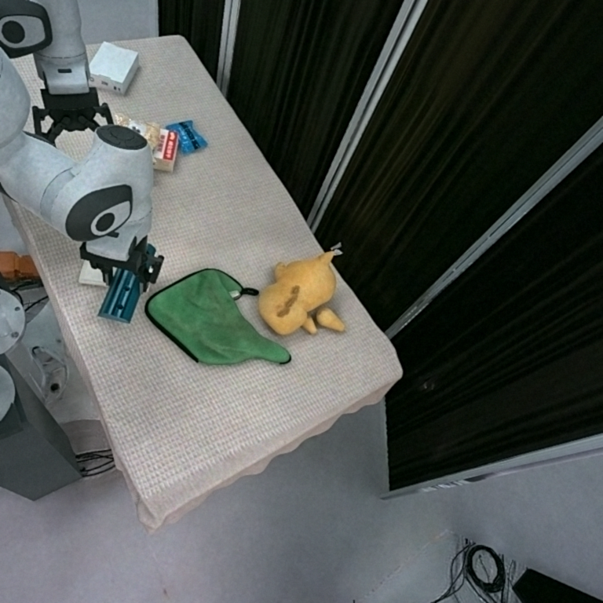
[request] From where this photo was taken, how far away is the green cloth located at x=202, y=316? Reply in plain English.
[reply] 1.000 m.
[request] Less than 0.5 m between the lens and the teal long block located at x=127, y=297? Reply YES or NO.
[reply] NO
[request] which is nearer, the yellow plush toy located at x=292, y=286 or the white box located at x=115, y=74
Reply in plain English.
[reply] The yellow plush toy is nearer the lens.
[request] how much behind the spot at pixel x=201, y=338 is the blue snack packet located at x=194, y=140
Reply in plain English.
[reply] 0.248 m more distance.
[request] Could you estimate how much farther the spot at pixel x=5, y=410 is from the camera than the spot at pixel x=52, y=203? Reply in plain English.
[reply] 0.178 m farther.
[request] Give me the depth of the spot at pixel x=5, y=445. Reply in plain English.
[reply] Estimated at 0.892 m.
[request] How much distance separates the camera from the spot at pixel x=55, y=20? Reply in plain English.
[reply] Looks like 0.765 m.
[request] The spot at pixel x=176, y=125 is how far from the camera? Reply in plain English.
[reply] 1.243 m.
